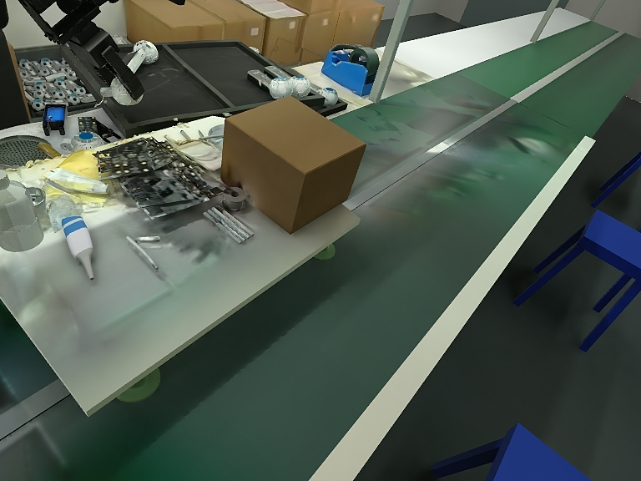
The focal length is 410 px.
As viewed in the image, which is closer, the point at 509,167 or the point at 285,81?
the point at 285,81

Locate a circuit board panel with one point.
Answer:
[127,166]

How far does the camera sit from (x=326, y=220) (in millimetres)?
806

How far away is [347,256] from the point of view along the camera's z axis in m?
0.876

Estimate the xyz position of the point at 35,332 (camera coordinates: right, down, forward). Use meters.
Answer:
(-0.368, 0.119, 0.522)

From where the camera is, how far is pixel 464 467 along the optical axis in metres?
1.168

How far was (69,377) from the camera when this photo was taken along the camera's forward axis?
494mm

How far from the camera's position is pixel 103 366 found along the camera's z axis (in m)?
0.513

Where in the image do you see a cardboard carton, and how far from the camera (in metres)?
(312,160), 0.690 metres

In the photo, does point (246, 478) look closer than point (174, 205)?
Yes

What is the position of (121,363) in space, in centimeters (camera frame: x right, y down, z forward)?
(-25.6, 15.8, 52.0)

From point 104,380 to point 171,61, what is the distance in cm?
99.2

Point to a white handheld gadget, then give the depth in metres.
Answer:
[260,79], 1.171 metres

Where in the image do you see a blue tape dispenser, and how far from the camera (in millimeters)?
[350,78], 1484 millimeters

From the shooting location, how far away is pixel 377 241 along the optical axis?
3.062ft

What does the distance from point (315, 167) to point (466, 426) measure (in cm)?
122.7

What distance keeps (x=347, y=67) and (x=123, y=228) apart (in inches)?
42.88

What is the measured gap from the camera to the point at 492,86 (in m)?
1.936

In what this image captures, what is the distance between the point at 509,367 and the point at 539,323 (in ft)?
1.175

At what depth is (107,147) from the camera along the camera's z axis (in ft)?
2.661

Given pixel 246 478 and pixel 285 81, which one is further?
pixel 285 81
